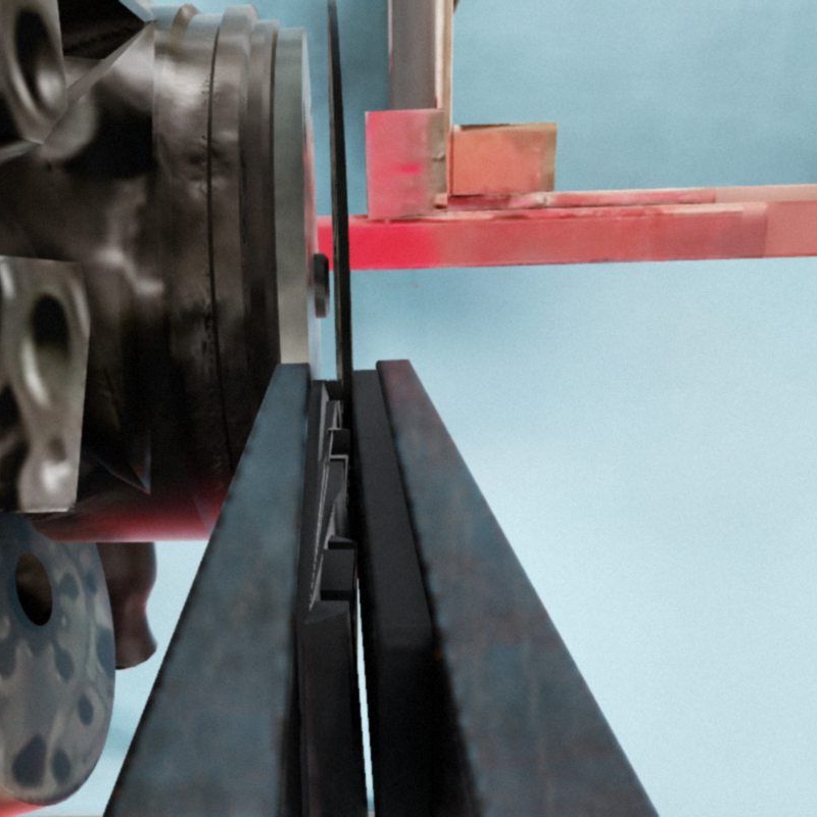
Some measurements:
<question>How far ahead, along the approach direction, is the round metal machine component located at (296, 307) from the gripper fingers?
[a] 3.2 cm
[b] 2.2 cm
[c] 4.6 cm</question>
<answer>c</answer>
<question>I need to line up with the round metal machine component located at (296, 307). How far sideways?</question>
<answer>left 0.7 cm</answer>
